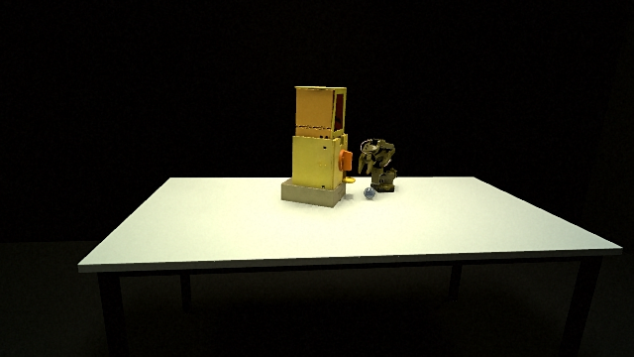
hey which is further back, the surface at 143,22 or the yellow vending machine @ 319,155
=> the surface at 143,22
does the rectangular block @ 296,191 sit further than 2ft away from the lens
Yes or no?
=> yes
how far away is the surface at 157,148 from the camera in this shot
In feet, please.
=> 8.7ft
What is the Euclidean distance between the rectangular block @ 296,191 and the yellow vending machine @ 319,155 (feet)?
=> 0.6ft
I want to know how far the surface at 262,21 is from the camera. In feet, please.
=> 8.2ft
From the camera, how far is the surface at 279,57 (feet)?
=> 8.4ft
